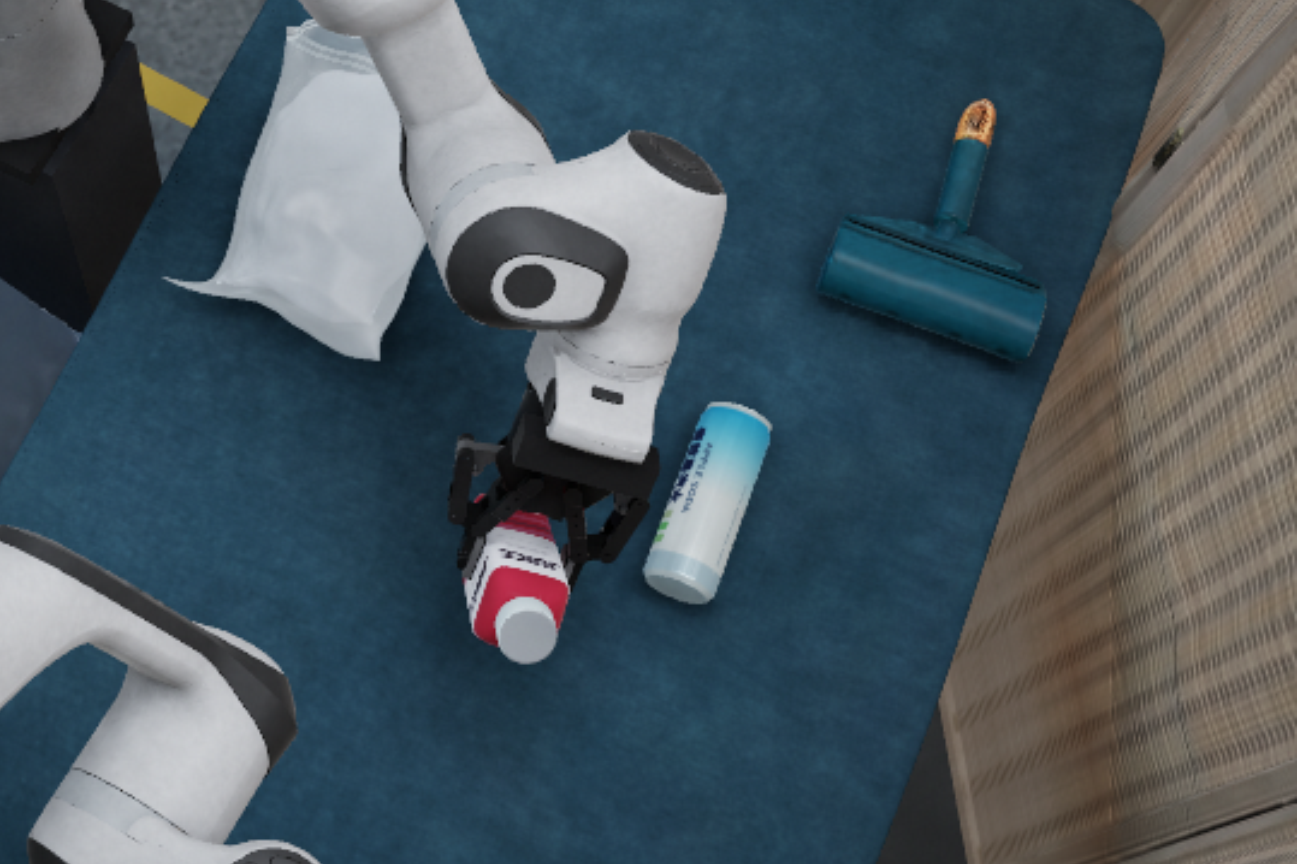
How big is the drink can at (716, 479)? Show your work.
Physical span ≈ 15.3 cm
Edges: (673, 596), (744, 406)
Apparent span = √((744 - 673)² + (596 - 406)²) = 203 px
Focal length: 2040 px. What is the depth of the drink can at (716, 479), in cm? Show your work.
Depth = focal length · physical span / apparent span = 2040 · 15.3 / 203 = 153.8 cm
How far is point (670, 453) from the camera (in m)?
1.597
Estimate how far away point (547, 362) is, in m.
1.306
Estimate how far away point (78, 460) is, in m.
1.588
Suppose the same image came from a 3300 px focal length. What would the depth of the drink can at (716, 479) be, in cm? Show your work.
Depth = focal length · physical span / apparent span = 3300 · 15.3 / 203 = 248.7 cm
